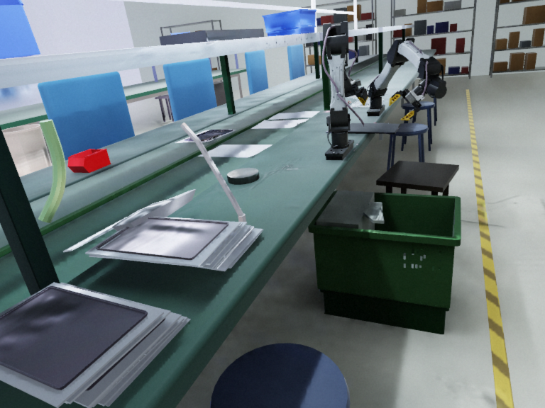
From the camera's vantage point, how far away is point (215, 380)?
1474 millimetres

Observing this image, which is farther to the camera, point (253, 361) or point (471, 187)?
point (471, 187)

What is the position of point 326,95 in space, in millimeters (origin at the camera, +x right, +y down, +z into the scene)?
(335, -666, 2403)

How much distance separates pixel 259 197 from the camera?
3.903ft

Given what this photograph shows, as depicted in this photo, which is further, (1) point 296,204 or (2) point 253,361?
(1) point 296,204

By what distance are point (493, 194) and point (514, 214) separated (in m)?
0.344

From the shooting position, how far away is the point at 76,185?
1557mm

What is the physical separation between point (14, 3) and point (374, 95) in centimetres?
171.2

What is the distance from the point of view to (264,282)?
83.0cm

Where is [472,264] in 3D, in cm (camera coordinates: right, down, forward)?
(101.9, 30.8, 196.5)

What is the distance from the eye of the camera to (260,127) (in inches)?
86.35

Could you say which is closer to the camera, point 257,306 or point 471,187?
point 257,306

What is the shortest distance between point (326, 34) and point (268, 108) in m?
1.493

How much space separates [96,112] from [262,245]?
1.871 m

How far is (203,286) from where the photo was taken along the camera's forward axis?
77.7 cm

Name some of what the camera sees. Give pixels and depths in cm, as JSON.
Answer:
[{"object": "grey disc", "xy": [250, 174], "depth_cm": 132.5}, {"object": "white paper sheet", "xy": [230, 151], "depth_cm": 177.4}, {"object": "green crate", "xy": [360, 249], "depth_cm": 152.2}, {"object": "red parts bin", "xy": [79, 161], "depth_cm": 168.1}]

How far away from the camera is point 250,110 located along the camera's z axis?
9.269 ft

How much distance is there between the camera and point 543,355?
1394 millimetres
